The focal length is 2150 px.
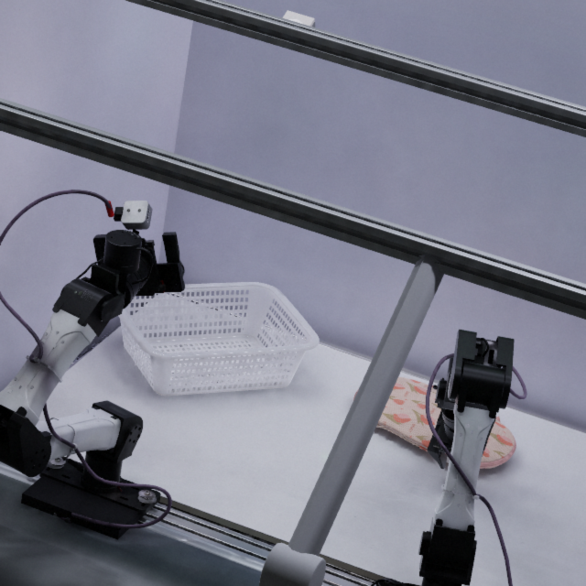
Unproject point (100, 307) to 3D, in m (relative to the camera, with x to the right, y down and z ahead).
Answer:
(-0.300, 0.022, 3.341)

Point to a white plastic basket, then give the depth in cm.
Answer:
[257,297], 419.8 cm

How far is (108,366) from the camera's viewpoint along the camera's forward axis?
402.3 centimetres

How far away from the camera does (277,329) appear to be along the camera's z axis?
429.9 centimetres

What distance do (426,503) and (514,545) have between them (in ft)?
0.583

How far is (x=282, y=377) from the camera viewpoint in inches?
160.95

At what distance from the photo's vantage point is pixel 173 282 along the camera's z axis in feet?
11.513

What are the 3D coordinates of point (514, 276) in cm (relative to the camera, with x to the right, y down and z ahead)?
(25.1, -1.8, 244.2)

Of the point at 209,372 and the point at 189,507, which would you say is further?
the point at 209,372

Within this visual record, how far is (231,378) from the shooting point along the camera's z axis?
398.3cm

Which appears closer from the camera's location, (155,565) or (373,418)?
(373,418)

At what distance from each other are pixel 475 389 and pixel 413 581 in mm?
384

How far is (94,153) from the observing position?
2.600 meters

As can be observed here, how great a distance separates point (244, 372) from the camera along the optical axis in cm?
409.0

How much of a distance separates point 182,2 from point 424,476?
1.252m

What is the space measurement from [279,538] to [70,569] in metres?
0.381

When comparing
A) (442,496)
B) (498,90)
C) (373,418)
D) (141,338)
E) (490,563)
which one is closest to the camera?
(373,418)

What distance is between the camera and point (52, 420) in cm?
343.7
